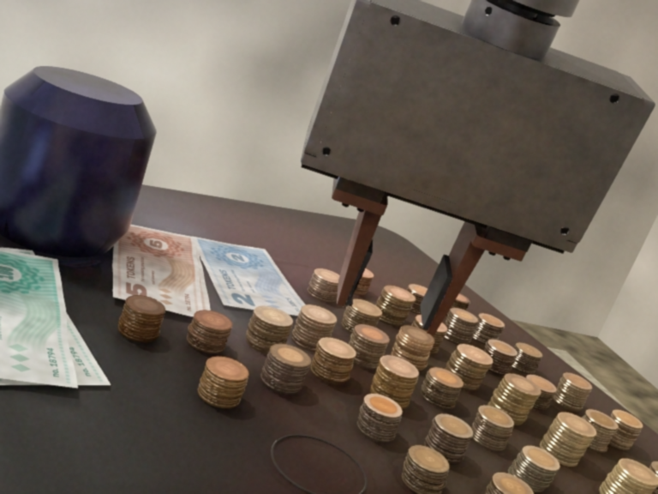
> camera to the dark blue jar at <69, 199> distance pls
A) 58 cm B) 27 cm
A) 58 cm
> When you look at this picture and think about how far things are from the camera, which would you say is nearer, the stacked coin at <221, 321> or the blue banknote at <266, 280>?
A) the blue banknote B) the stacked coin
B) the stacked coin
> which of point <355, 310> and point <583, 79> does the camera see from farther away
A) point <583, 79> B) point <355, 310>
B) point <355, 310>
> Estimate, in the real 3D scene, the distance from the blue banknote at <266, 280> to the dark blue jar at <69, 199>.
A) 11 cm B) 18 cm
B) 18 cm
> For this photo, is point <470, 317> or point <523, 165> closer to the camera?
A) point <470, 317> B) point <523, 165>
B) point <523, 165>
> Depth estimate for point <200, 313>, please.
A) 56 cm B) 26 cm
A) 56 cm
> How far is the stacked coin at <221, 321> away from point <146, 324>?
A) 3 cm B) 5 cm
B) 5 cm
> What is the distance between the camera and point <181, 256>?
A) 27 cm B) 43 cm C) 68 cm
C) 68 cm
